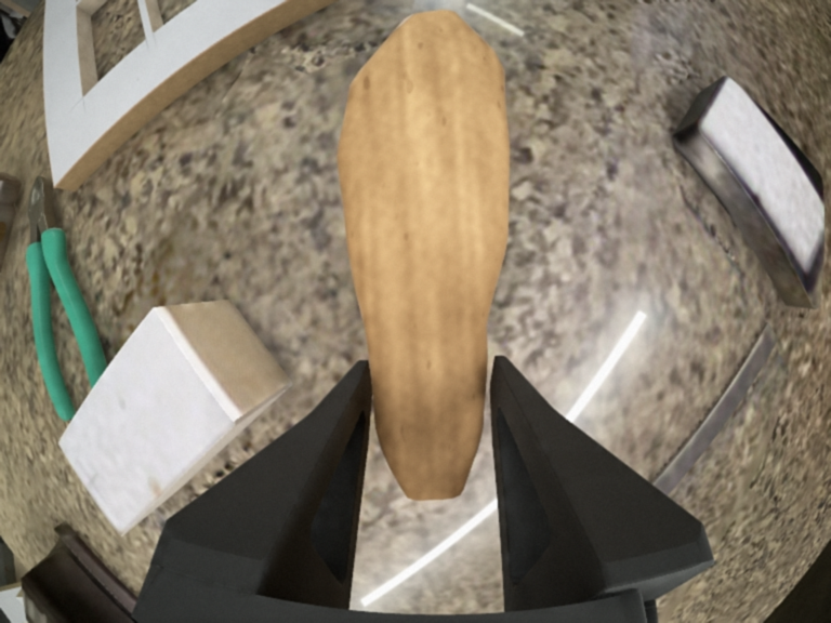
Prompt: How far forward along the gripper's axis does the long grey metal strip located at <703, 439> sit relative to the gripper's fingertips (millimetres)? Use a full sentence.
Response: Ignoring sideways offset, the long grey metal strip located at <703, 439> is ahead of the fingertips along the tool axis by 11 millimetres.

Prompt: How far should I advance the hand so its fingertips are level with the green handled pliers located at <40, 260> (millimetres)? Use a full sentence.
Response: The approach-axis offset between the TCP and the green handled pliers located at <40, 260> is 58 millimetres.

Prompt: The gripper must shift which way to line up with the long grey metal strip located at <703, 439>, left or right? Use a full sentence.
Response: To line up with the long grey metal strip located at <703, 439>, the gripper must shift right.

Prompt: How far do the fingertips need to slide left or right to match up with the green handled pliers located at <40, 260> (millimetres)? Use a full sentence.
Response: Relative to the jaws, the side-to-side position of the green handled pliers located at <40, 260> is 237 millimetres left.

